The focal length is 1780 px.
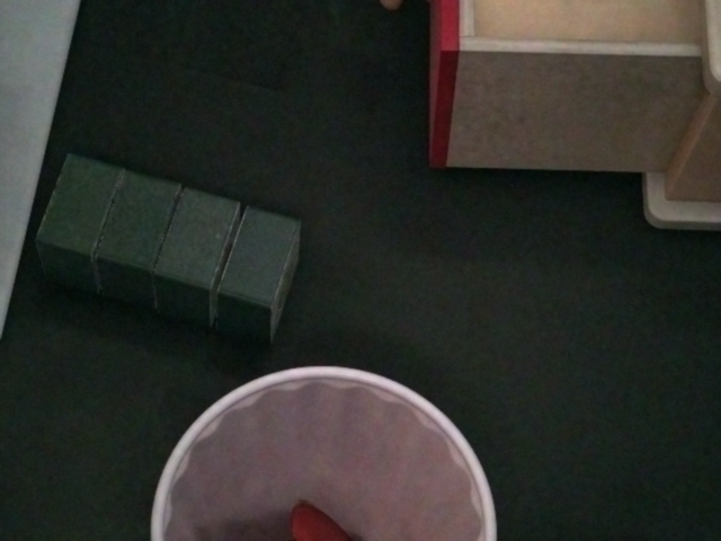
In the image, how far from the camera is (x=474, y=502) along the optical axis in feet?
1.72

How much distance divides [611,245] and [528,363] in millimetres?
60

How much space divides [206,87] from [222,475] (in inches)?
7.78

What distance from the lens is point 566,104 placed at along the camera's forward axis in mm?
635

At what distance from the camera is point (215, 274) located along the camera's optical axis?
24.65 inches

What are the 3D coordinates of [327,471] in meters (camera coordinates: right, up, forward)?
(-0.011, -0.066, 0.588)

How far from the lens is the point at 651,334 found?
667mm

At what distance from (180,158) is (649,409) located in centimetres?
20.1

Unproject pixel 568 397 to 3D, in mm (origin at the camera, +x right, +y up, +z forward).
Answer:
(76, -47, 655)

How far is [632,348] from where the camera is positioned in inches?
26.15

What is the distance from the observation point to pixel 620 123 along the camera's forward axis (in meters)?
0.65

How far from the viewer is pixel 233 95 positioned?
2.289 ft

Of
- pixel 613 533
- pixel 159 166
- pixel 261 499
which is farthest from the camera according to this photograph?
pixel 159 166

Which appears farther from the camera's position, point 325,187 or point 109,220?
point 325,187

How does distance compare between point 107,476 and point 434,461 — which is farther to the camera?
point 107,476

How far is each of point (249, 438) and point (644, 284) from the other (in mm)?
195

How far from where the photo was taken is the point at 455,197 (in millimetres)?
685
